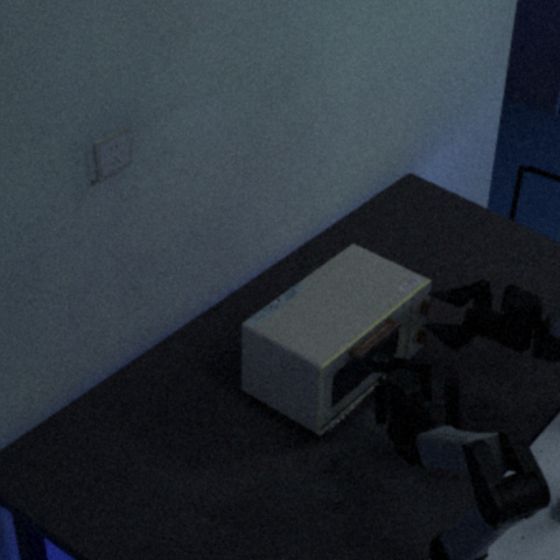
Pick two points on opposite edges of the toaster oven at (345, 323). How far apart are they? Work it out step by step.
Actual size ≈ 40.0 cm
Edges: (261, 400), (405, 269)
Apparent size = sqrt((405 - 261)^2 + (400 - 269)^2) = 195 px
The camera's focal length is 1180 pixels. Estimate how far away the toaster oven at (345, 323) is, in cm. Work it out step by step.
Depth = focal length * actual size / apparent size = 1180 * 40.0 / 195 = 242.1 cm
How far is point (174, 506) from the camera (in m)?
2.16
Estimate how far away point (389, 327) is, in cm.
229.4
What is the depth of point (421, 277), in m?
2.40
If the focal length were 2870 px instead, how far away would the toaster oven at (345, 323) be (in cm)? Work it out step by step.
Depth = focal length * actual size / apparent size = 2870 * 40.0 / 195 = 588.7 cm
